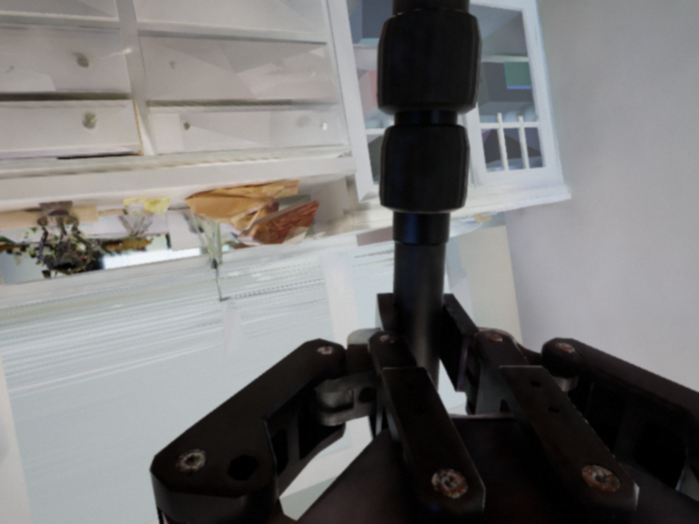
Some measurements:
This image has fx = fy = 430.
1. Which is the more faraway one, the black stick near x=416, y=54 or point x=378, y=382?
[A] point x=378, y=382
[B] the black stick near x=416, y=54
[B]
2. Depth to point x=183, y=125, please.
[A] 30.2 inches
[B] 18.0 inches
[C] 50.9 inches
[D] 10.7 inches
[C]
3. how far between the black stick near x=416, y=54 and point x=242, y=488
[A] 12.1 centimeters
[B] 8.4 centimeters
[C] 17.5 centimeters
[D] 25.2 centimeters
[A]
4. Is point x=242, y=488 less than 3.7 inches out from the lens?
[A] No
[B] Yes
[B]
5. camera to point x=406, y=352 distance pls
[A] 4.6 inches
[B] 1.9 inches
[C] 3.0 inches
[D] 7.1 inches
[A]
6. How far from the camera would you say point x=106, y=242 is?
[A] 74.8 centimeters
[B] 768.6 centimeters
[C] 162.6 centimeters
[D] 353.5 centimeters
[C]
